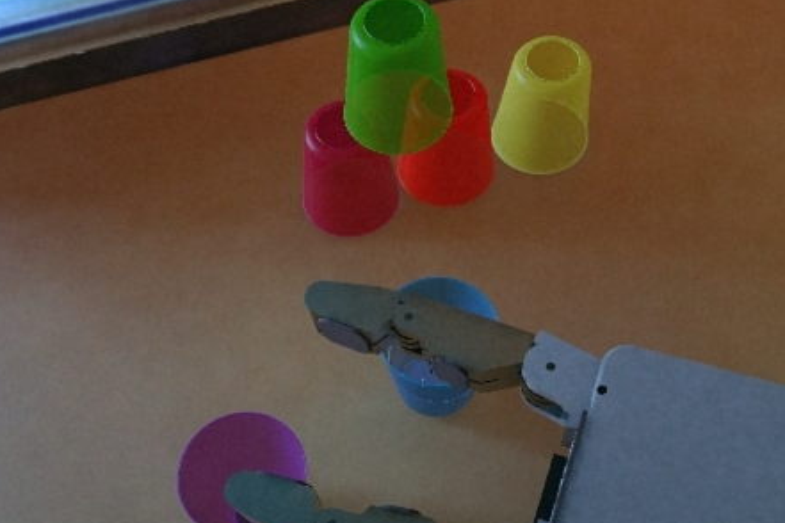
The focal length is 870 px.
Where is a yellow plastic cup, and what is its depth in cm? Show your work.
Pixel: (547, 75)
Edge pixels: (538, 174), (543, 37)
Span in the image = √((543 − 538)² + (174 − 37)²) = 137 px
Real span ≈ 10.3 cm
Depth = focal length × real span / span in the image = 870 × 10.3 / 137 = 65.4 cm
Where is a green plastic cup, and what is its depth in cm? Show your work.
Pixel: (404, 120)
Edge pixels: (347, 73), (446, 73)
Span in the image = 446 − 347 = 99 px
Real span ≈ 6.6 cm
Depth = focal length × real span / span in the image = 870 × 6.6 / 99 = 58.0 cm
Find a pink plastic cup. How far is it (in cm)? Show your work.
Pixel: (331, 193)
Edge pixels: (304, 168), (392, 168)
Span in the image = 392 − 304 = 88 px
Real span ≈ 6.7 cm
Depth = focal length × real span / span in the image = 870 × 6.7 / 88 = 66.2 cm
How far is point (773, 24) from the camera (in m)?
0.74
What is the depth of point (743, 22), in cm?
74.7
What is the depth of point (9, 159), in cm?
73.7
